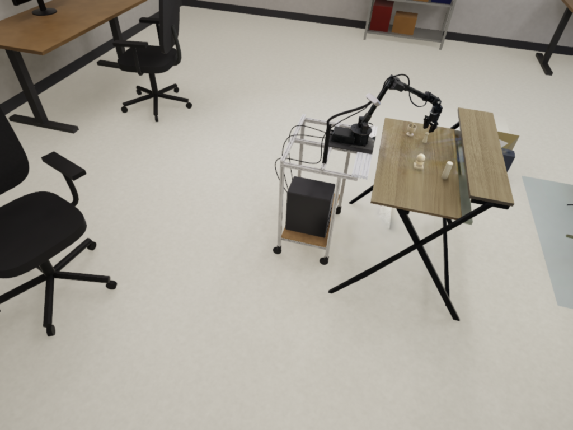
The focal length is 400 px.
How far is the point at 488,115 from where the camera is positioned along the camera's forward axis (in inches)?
86.24

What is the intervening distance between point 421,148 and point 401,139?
5.03 inches

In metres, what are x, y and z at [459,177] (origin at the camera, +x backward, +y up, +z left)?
(-1.988, 0.186, -0.861)

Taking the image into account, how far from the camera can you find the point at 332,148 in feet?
7.160

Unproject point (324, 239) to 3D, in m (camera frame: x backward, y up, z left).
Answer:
(-2.395, -0.146, -0.227)

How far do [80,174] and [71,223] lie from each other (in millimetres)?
250

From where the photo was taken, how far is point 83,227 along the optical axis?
78.78 inches

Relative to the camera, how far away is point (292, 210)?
2316mm

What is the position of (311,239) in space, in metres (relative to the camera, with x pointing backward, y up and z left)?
(-2.387, -0.149, -0.149)

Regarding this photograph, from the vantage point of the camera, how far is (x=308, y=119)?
93.54 inches

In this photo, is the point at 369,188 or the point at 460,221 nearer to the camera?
the point at 460,221

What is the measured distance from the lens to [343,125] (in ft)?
7.690

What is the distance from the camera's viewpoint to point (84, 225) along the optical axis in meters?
2.007

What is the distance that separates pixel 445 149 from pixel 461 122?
0.157 m

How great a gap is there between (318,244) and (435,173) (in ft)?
2.518

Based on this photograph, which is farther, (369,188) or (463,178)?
(369,188)

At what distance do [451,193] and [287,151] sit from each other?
2.735 feet

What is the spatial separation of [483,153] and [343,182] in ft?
2.985

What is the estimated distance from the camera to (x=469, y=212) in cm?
179.8

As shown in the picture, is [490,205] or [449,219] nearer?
[490,205]

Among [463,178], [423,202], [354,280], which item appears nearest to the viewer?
[423,202]

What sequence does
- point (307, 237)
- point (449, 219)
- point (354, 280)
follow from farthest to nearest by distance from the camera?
point (449, 219), point (307, 237), point (354, 280)

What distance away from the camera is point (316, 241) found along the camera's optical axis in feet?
7.816
